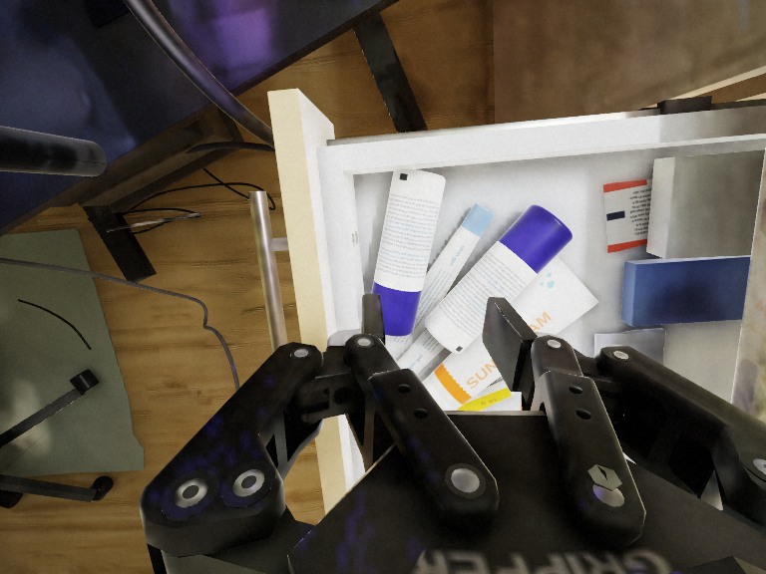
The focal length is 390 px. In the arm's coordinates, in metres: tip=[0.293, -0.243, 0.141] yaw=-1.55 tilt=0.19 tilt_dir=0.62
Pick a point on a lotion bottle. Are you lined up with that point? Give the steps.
Lotion bottle: at (398, 288)
Going straight down, the gripper lands at: (419, 265)
Gap right in the picture ≈ -0.013 m
Gap up in the picture ≈ -0.017 m
Picture right, in the arm's axes = (cos(yaw), sin(yaw)) = (cos(-1.55), sin(-1.55)) = (0.021, -1.000)
Picture up, in the arm's axes = (-sin(yaw), cos(yaw)) = (1.000, 0.021)
Move = gap right × picture right + gap up × picture up = -0.013 × (0.021, -1.000) + (-0.017) × (1.000, 0.021) = (-0.017, 0.013) m
Target = tip + move = (0.293, -0.243) + (-0.017, 0.013) = (0.276, -0.230) m
Length of the move = √((-0.017)² + 0.013²) = 0.021 m
Lined up (within 0.02 m)? 0.021 ≥ 0.02, so no
